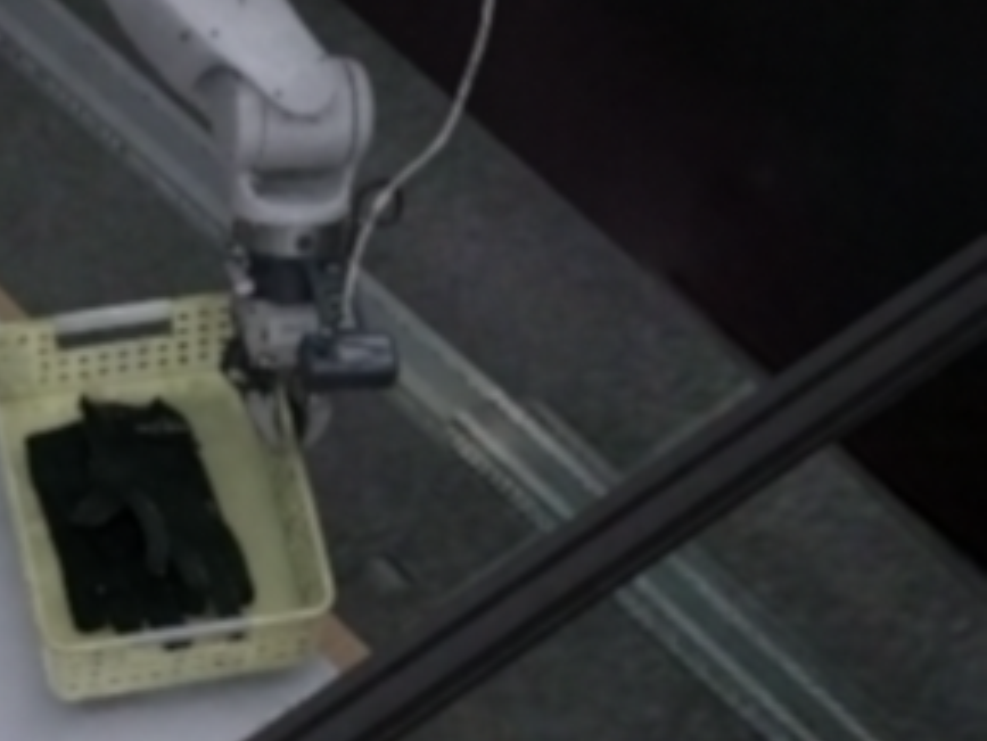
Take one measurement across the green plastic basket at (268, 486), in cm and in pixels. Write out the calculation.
Real size ≈ 28.3 cm
Edges: (116, 308), (201, 679)
Size in the image = √((201 − 116)² + (679 − 308)²) = 381 px
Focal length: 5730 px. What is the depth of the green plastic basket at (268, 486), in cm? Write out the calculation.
Distance = focal length × real size ÷ size in the image = 5730 × 28.3 ÷ 381 = 425.6 cm
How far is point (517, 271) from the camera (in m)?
5.09
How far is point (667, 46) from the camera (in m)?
4.62
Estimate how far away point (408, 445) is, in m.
4.96
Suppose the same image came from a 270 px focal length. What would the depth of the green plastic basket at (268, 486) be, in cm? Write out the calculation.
Distance = focal length × real size ÷ size in the image = 270 × 28.3 ÷ 381 = 20.1 cm
